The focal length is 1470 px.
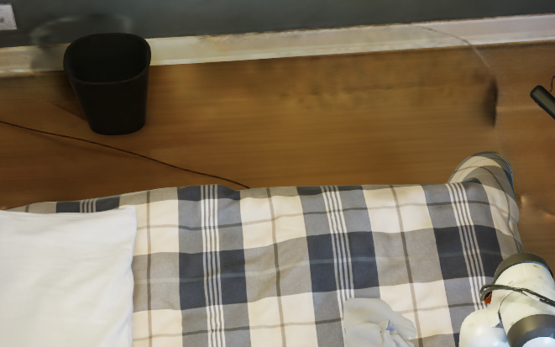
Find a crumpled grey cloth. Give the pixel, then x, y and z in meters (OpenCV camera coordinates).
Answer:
[371,338], at (0.216, 0.378, 3.369)

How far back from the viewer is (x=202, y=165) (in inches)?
180.09

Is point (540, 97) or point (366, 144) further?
point (366, 144)

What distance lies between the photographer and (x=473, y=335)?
2.625 meters

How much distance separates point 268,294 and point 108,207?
0.476 m

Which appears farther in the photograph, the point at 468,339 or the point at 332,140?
the point at 332,140

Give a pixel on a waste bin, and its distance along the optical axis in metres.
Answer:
(125,81), 4.441 metres

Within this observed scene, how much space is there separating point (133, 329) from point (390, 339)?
600mm

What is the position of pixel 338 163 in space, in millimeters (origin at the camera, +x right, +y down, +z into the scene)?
(190, -31, 4562)

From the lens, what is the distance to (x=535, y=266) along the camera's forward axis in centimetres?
262.4

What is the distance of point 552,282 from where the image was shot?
261.4 centimetres

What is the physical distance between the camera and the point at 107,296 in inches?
133.76

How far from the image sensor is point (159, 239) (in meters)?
3.568

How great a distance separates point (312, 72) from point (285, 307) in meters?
1.503

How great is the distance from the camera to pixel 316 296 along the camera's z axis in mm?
3471

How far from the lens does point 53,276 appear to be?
11.192 feet

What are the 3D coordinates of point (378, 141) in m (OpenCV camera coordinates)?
(0.316, -0.100, 4.614)

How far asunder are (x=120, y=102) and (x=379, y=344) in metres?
1.496
